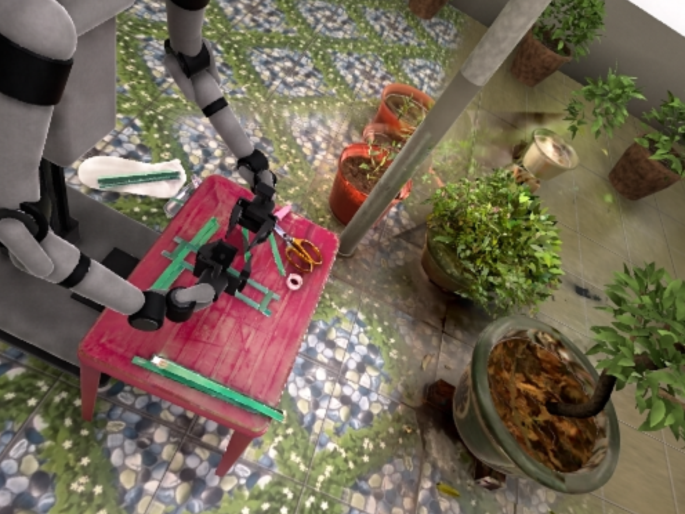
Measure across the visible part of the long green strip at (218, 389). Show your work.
Physical size ≈ 29.3 cm
Opposite edges: (158, 362), (285, 419)
Size in the image = sqrt((285 - 158)^2 + (419 - 362)^2) = 139 px
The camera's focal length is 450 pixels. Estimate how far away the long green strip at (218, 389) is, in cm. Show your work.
Depth = focal length * physical size / size in the image = 450 * 29.3 / 139 = 94.9 cm
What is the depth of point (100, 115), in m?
0.87
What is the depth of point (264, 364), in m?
1.04
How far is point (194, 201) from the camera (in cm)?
121.0
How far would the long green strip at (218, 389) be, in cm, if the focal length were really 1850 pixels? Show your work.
Depth = focal length * physical size / size in the image = 1850 * 29.3 / 139 = 390.0 cm
